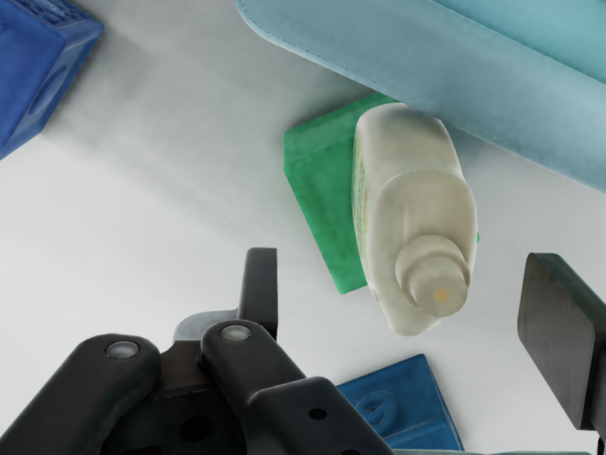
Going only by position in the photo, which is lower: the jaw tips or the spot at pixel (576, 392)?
the spot at pixel (576, 392)
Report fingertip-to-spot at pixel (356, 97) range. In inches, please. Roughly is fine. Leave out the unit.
5
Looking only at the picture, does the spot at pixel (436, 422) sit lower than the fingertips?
yes
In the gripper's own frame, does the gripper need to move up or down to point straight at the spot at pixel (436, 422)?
down
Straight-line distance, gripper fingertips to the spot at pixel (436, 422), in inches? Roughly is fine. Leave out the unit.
5
